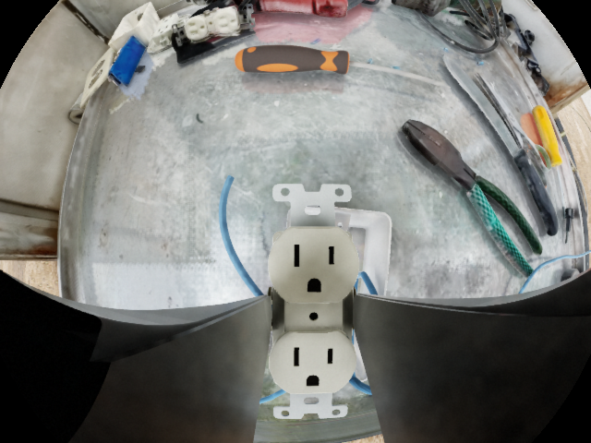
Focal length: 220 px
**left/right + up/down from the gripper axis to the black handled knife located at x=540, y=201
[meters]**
right by 0.283, then up by 0.022

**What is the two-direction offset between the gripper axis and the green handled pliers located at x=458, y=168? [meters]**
right by 0.134, then up by 0.039

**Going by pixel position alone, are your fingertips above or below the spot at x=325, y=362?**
above

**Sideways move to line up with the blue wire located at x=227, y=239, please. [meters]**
left by 0.040

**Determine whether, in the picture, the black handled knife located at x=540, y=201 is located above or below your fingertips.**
above

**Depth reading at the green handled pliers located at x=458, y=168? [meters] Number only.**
0.153

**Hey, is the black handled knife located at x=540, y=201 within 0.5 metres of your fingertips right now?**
yes

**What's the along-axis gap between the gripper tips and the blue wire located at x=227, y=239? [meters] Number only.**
0.032

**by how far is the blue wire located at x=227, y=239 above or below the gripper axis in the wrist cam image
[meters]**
up by 0.010

